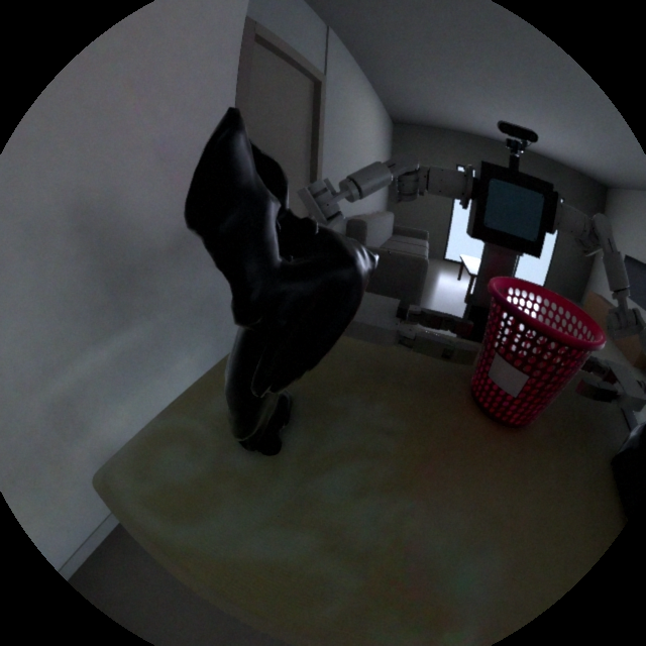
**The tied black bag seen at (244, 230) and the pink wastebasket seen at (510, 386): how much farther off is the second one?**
210 mm.

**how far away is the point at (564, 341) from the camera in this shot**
248 mm.

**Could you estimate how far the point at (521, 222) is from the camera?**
615 mm.

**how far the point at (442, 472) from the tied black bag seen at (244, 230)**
435 mm.

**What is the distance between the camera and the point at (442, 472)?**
330 mm.

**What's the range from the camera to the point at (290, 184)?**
1497 mm.

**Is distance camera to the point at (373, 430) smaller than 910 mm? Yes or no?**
Yes.

